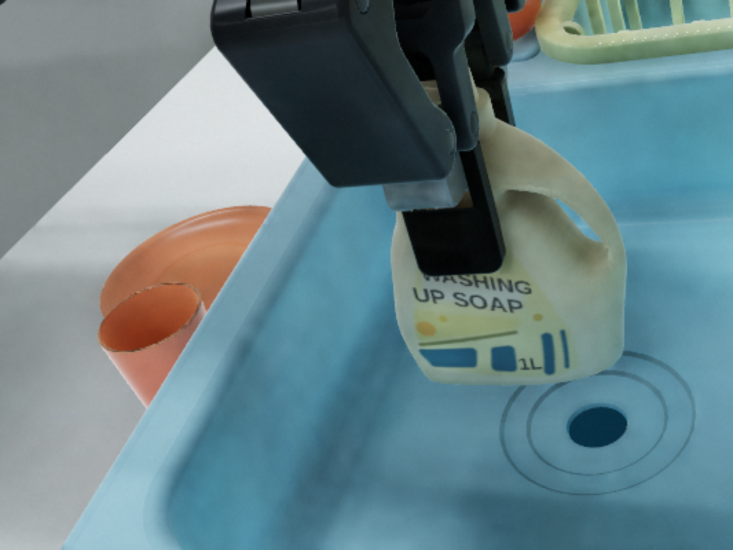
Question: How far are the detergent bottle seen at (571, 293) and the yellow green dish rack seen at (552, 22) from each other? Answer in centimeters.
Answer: 14.2

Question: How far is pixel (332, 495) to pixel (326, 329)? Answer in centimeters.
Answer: 5.2

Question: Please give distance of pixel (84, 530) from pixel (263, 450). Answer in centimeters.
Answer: 6.0

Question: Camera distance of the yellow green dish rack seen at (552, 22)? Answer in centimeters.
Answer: 38.0

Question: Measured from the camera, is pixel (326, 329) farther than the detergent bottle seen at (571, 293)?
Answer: yes

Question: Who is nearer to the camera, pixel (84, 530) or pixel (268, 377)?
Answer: pixel (84, 530)

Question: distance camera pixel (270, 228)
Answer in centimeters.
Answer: 34.0

